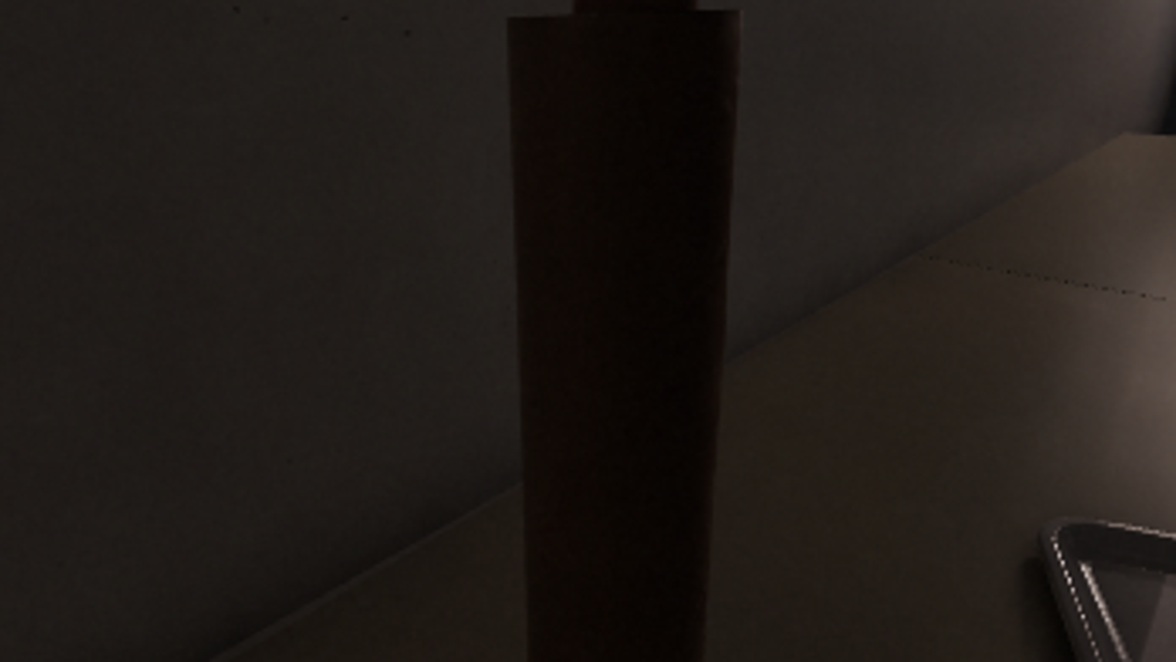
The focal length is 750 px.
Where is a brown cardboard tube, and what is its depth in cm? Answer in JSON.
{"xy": [586, 119], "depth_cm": 14.5}
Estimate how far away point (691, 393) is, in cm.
16.5
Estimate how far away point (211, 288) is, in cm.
29.9
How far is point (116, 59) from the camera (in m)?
0.259
